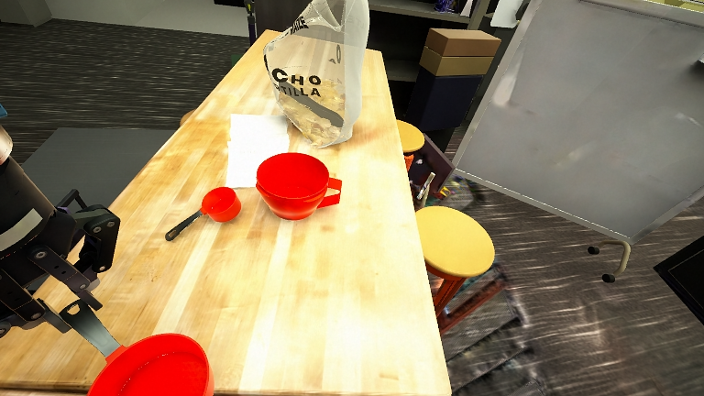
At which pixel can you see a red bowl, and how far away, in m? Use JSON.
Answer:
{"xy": [303, 182], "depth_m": 0.616}

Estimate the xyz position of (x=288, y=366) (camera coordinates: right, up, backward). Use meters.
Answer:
(-0.086, -0.227, -0.376)

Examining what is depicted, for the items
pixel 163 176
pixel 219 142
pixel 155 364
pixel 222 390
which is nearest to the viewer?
pixel 155 364

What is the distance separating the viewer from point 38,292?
1.293 ft

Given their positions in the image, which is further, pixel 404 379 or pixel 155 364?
pixel 404 379

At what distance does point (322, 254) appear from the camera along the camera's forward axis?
511 millimetres

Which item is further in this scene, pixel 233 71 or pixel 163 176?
pixel 233 71

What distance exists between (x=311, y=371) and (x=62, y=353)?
0.31m

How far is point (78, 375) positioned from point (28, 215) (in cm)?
28.4

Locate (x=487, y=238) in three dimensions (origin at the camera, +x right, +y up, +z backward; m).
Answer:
(0.498, -0.150, -1.028)

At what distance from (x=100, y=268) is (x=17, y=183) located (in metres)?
0.11

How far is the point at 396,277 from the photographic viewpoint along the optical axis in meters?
0.50

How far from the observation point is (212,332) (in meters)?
0.39

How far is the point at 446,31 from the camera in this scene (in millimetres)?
1639

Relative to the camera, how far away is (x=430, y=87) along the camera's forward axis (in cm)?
173.5

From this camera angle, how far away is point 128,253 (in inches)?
17.95

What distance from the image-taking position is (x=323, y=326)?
16.53 inches

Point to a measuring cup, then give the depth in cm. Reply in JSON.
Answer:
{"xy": [225, 203], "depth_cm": 54.8}

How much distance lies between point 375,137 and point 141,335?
68.3cm
